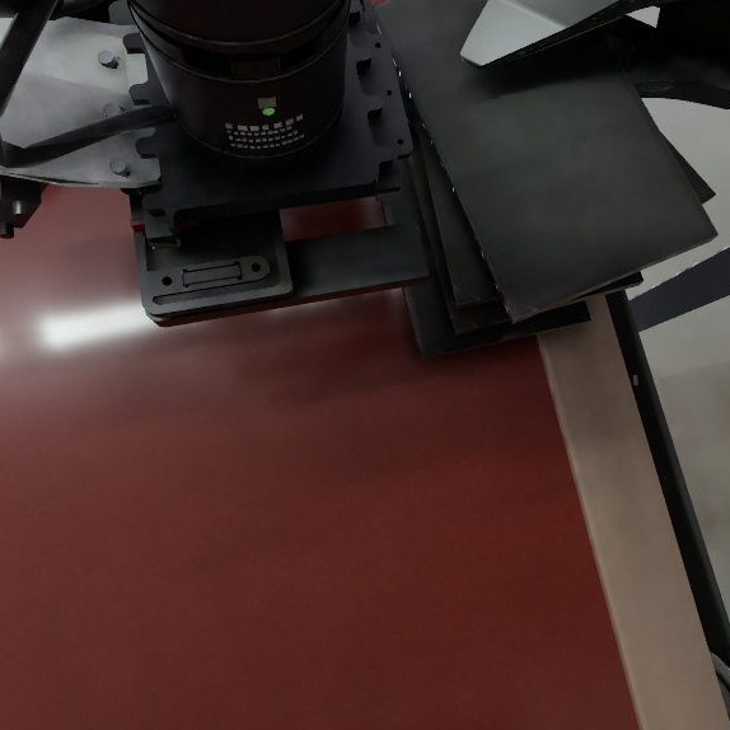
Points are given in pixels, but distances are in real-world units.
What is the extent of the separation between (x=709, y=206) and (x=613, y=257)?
1148 millimetres

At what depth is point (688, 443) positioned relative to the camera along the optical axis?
1.07m

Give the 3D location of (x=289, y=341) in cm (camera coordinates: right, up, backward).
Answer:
(-3.7, 1.2, -28.2)

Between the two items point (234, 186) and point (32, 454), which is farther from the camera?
point (32, 454)

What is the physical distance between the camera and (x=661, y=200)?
0.22 m

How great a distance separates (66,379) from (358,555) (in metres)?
0.16

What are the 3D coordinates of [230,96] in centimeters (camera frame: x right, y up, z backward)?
(-3.5, 7.0, -14.3)

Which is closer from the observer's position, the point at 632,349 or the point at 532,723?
the point at 532,723

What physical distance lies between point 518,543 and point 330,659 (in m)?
0.10

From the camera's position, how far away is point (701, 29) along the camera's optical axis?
0.803 ft

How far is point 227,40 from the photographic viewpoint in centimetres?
12.3

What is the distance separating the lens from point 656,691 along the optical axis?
26.0cm

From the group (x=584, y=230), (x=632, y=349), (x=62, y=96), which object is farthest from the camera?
(x=632, y=349)

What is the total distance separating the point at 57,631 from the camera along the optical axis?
0.854ft

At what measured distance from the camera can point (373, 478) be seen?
10.77 inches

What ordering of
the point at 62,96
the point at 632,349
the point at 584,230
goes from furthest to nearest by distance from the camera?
1. the point at 632,349
2. the point at 584,230
3. the point at 62,96

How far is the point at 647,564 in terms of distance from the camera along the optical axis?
26.9 cm

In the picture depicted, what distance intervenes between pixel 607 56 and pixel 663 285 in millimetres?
461

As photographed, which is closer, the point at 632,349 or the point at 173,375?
the point at 173,375

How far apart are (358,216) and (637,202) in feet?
0.44

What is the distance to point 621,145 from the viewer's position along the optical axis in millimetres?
230

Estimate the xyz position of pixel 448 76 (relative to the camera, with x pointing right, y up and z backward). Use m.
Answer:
(0.039, 0.134, -0.251)

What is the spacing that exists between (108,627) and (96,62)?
23.0 centimetres
